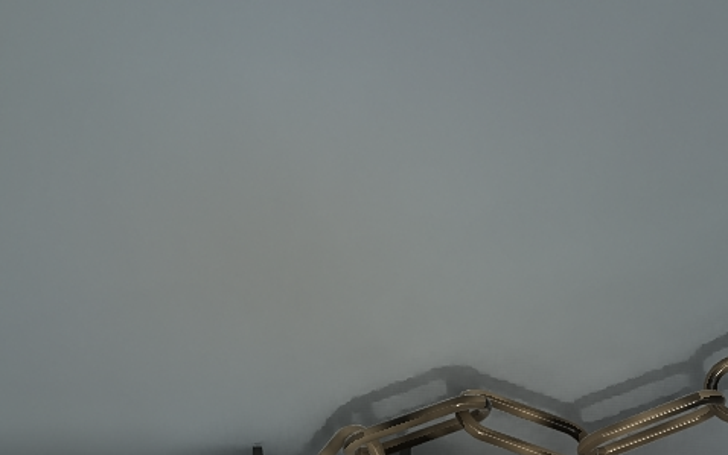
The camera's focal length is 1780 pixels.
Between the chain bracelet seen at (x=346, y=440) and the spot at pixel (x=433, y=432), what's the distance?
=> About 0.007 m
How distant is the spot at pixel (x=483, y=417) from the spot at pixel (x=463, y=407)?
=> About 0.004 m
How far from the camera would you say the chain bracelet seen at (x=346, y=440) is?
=> About 0.137 m
Length of the straight line joining the spot at pixel (x=425, y=431) and the spot at pixel (x=367, y=440)?
=> About 0.005 m
Camera-to-spot at pixel (x=349, y=442) range?
=> About 0.137 m
